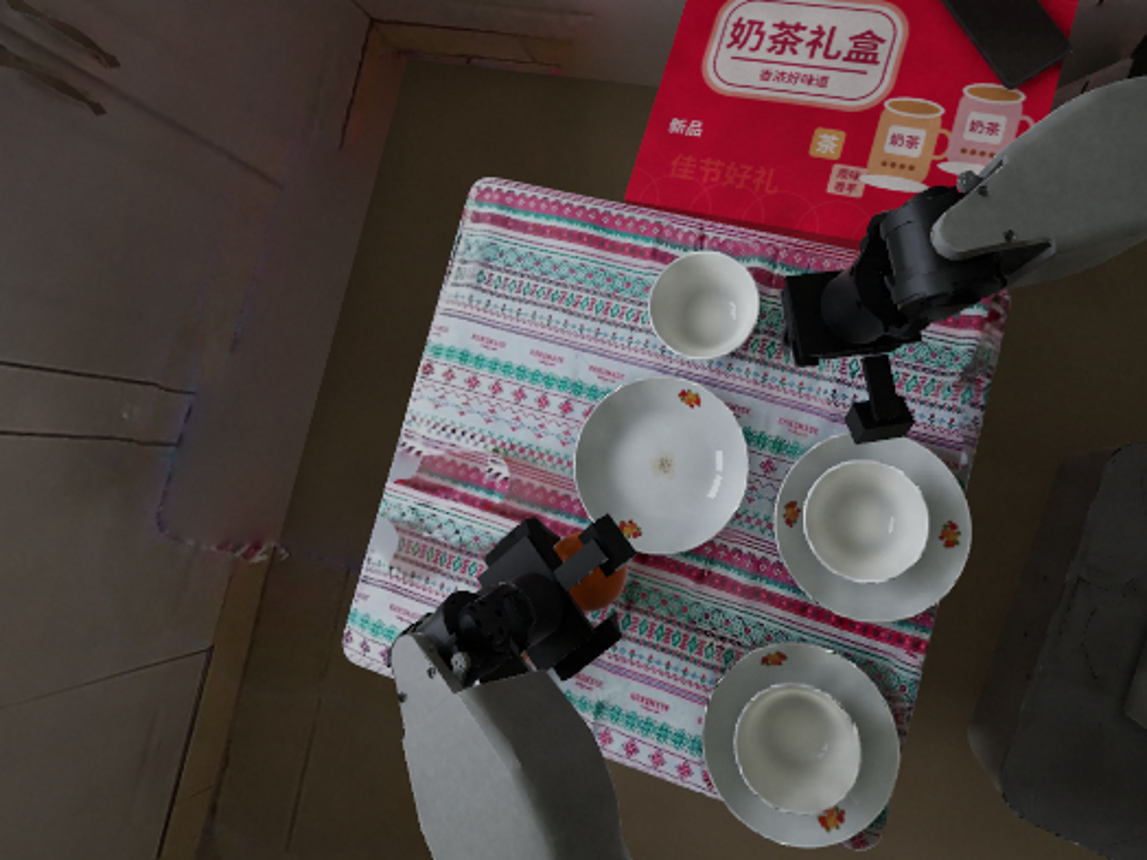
[INFO] the white bowl located at <701, 292> width: 111 mm
[INFO] Euclidean distance the white bowl located at <701, 292> to the white round plate located at <681, 502>: 220 mm
[INFO] the white bowl located at <701, 292> z distance from camera: 801 mm
